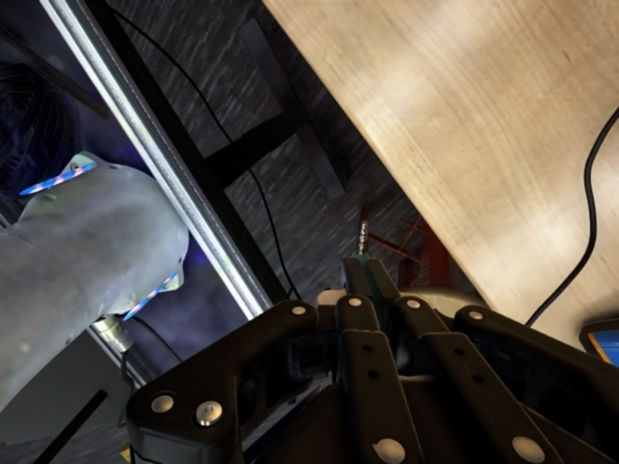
How far away from the viewer does the black cable at [587, 168] sit in cm?
Answer: Looks like 18.9 cm.
What's nearer the camera in this picture, point [19, 272] or the green audio jack at [360, 253]?
Answer: the green audio jack at [360, 253]
If I'm looking through this camera, how far away is point [435, 80] in cm?
Answer: Depth: 22.3 cm.
Does the camera see point [153, 55] from a shorter distance than point [289, 88]?
Answer: no
Tell me the distance between the camera and point [272, 314]. (in cm)
Answer: I'd say 11.1 cm.
